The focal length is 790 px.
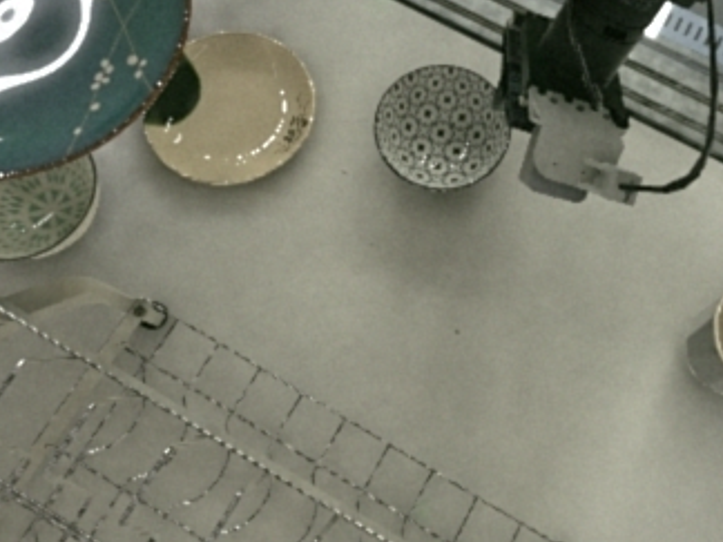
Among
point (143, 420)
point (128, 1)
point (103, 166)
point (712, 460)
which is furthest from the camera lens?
point (103, 166)

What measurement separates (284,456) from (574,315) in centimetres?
26.4

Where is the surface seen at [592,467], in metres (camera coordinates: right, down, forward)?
(0.189, 0.160, 0.639)

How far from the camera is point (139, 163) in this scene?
73.5 centimetres

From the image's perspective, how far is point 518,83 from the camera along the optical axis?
531 mm

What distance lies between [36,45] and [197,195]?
0.727 ft

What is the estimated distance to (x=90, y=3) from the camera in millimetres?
524

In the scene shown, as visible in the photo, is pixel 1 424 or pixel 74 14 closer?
pixel 74 14

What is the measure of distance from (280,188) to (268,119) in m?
0.07

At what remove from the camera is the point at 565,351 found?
2.169ft

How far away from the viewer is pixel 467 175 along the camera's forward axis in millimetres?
683

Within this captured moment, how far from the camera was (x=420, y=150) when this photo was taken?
70.3 cm

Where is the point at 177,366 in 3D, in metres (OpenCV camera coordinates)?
(-0.145, 0.075, 0.691)

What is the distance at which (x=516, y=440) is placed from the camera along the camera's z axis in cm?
65.0

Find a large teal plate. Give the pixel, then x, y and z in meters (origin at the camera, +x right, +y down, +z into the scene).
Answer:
[16,76], at (-0.210, -0.123, 0.520)

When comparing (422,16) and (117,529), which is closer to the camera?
(117,529)

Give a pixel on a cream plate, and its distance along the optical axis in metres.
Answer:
[239, 99], 0.736 metres

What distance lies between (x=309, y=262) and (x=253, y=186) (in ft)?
0.28

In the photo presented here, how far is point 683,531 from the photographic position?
621 millimetres
